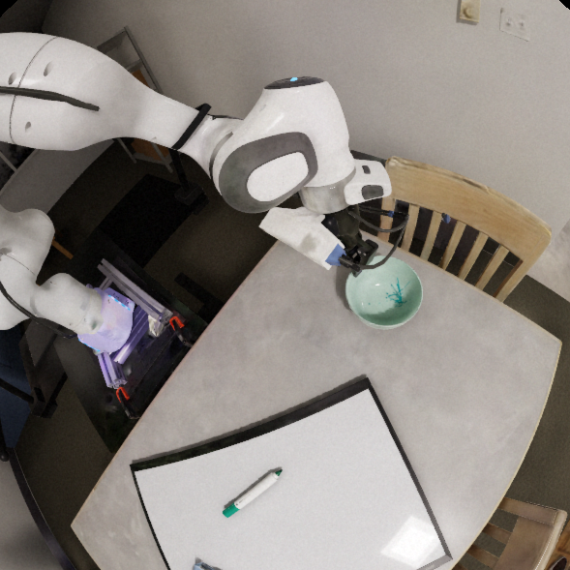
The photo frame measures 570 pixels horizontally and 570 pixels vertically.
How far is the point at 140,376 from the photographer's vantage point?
61.5 cm

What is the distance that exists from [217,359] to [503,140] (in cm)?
134.3

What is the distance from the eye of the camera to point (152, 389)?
23.84 inches

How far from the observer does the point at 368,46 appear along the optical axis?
0.838m

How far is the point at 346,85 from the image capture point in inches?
42.80

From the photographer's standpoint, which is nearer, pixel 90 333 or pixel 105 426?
pixel 90 333

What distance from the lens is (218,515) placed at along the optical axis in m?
0.398

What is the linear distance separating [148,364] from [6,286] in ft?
1.323

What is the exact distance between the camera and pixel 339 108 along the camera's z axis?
262mm

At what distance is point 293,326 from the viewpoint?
57.7cm

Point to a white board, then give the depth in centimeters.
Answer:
[356, 539], 33.0 centimeters

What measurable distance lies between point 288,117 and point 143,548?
87.7 centimetres

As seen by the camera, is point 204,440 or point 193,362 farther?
point 193,362

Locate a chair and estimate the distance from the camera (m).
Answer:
(416, 177), 0.555 m

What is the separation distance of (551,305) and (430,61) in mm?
1428

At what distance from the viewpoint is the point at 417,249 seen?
1434mm

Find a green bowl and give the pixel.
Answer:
[377, 298]

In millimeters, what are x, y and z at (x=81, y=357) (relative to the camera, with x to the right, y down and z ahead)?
(-666, 230, 708)

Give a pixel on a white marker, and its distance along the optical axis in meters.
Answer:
[257, 488], 0.403 meters

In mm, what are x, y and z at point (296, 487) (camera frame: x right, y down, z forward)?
(20, 367, 406)

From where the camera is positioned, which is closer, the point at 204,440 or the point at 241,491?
the point at 241,491
